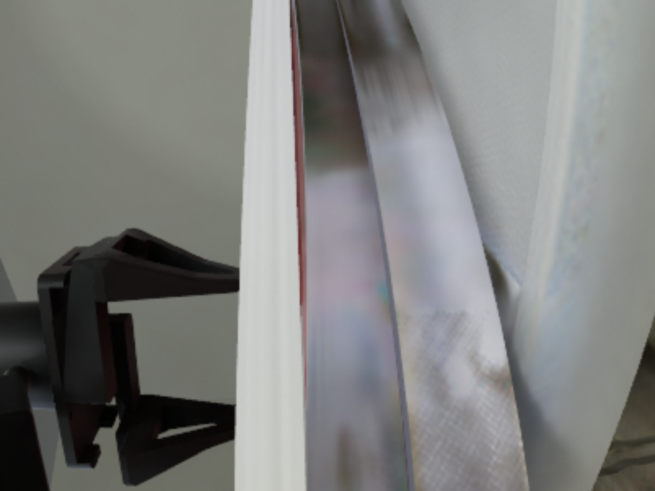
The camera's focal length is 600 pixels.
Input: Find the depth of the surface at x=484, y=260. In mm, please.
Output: 188 mm
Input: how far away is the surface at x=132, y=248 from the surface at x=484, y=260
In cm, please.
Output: 17.7 cm
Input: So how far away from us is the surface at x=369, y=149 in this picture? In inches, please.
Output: 8.4 in
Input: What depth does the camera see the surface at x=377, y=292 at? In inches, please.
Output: 7.3 in
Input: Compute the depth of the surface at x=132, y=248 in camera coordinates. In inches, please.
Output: 11.3 in
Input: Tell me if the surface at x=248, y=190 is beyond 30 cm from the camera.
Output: No
